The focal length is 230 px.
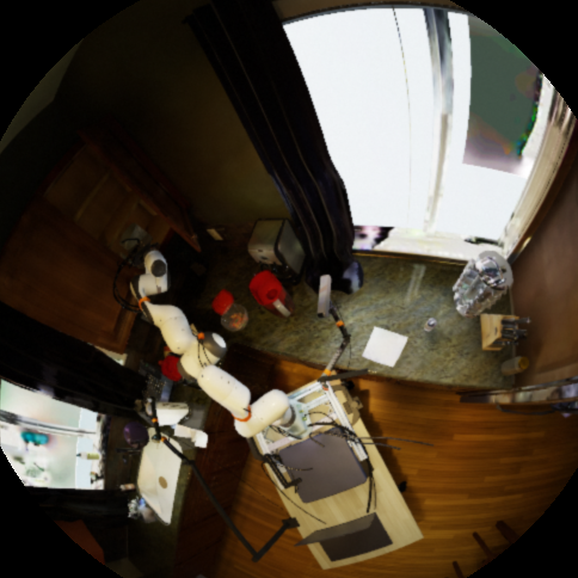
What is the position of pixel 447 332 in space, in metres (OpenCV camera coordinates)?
(0.771, 0.210, 0.915)

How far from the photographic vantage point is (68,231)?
0.61m

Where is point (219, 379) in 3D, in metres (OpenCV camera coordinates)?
(-0.231, 0.295, 0.689)

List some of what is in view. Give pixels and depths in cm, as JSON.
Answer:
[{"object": "white paper sheet", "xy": [382, 346], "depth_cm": 100.9}, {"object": "dark purple disc", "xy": [130, 429], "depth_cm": 101.6}, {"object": "spice rack", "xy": [471, 294], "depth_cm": 77.7}]

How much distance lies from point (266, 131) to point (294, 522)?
180.5 cm

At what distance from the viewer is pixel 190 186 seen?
110.9cm

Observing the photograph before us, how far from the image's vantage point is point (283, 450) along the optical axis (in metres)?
0.98

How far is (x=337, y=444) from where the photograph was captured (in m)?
0.92

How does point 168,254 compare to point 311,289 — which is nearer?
point 311,289

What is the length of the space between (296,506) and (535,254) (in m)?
1.75

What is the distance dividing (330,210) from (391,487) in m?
1.35

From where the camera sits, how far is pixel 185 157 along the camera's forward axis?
35.51 inches

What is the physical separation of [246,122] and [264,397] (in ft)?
3.20

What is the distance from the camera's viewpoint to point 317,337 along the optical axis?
3.780ft

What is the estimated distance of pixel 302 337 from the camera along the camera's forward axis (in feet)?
3.87

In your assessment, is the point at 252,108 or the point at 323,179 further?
the point at 323,179

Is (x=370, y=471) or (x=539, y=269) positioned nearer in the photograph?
(x=539, y=269)

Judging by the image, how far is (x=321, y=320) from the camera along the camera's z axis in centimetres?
118.4
